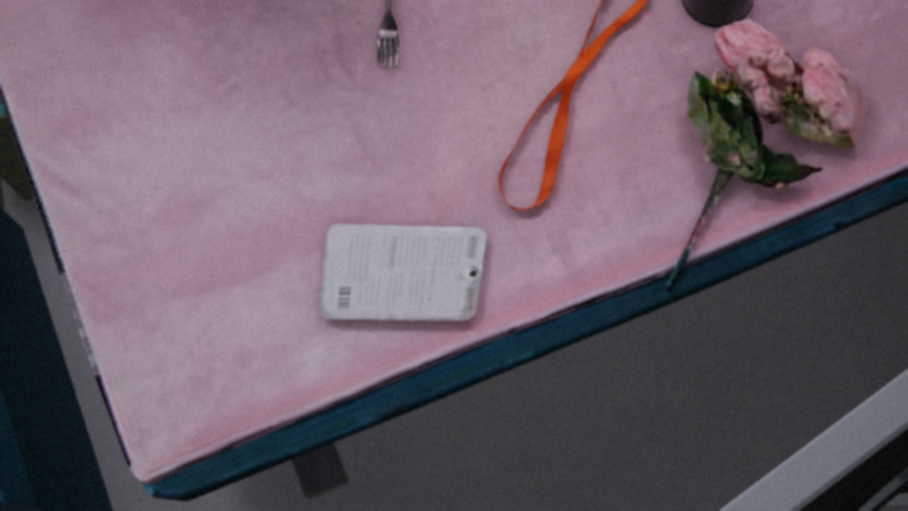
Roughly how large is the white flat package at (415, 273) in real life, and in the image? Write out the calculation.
Physical size ≈ 17.5 cm
Edge pixels: (323, 271), (480, 275)
Size in the image = √((480 - 323)² + (275 - 271)²) = 157 px
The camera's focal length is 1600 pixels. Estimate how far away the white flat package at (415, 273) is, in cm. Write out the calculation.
Distance = focal length × physical size / size in the image = 1600 × 17.5 / 157 = 178.3 cm
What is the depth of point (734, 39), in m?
1.785
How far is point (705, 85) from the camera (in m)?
1.788
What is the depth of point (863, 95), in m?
1.782
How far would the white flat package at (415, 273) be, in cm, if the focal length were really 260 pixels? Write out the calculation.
Distance = focal length × physical size / size in the image = 260 × 17.5 / 157 = 29.0 cm
